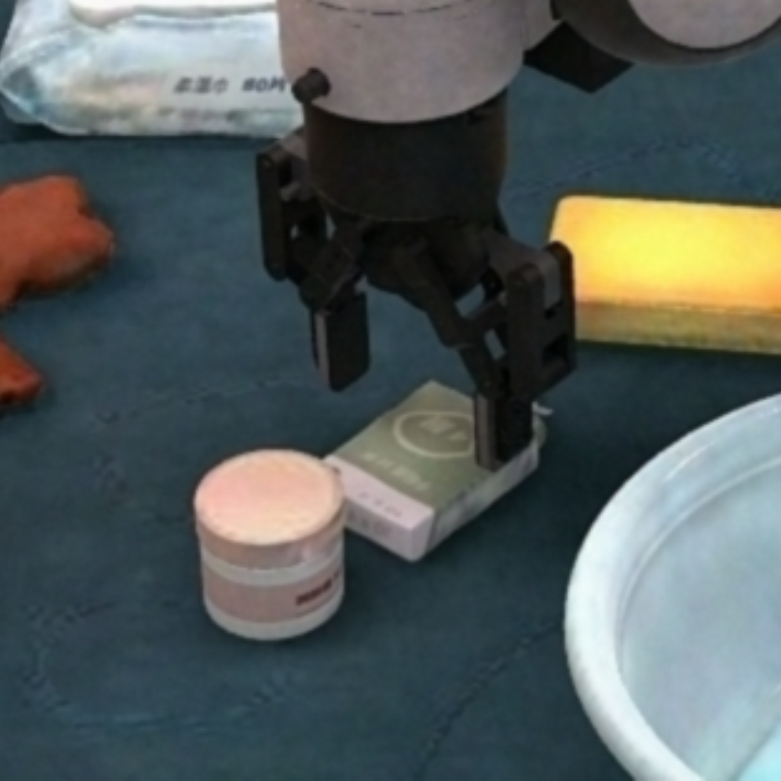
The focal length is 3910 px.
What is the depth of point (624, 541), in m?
1.352
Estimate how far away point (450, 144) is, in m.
1.398
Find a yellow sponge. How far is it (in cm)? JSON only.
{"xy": [752, 267], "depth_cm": 160.1}
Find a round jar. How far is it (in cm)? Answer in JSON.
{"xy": [297, 586], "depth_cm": 144.3}
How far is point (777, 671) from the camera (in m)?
1.426
